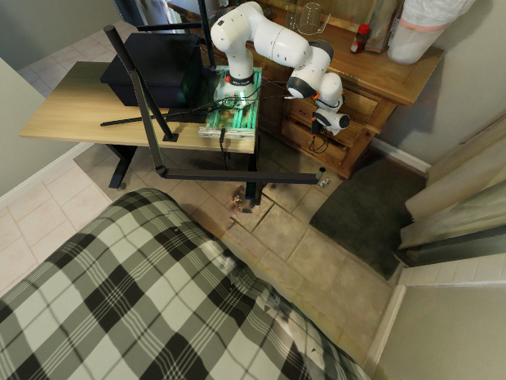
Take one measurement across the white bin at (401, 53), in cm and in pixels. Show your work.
Real size ~ 16.2 cm
Edges: (412, 63), (417, 31)
Size in pixels = sqrt((417 - 412)**2 + (63 - 31)**2) = 32 px
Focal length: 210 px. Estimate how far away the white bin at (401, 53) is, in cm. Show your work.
Depth = focal length * real size / size in pixels = 210 * 16.2 / 32 = 106.3 cm
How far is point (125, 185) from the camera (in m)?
1.739
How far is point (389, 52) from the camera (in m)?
1.109
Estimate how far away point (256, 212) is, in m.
1.616
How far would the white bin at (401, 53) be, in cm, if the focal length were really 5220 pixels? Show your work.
Depth = focal length * real size / size in pixels = 5220 * 16.2 / 32 = 2642.6 cm
